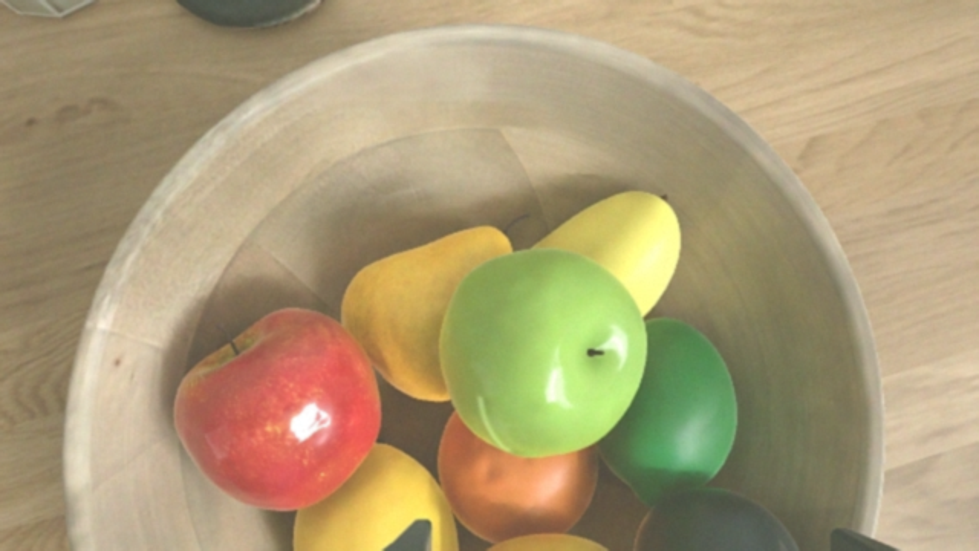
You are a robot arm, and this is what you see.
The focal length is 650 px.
Set the gripper width for the green apple at [517, 387]: how wide is it in mm? Just the number. 77
Need depth of the green apple at [517, 387] from the camera. (Unit: mm) Just the number. 216
Teleop here, how wide is the red apple at [269, 392] so I can set the jaws in mm? Just the number. 78
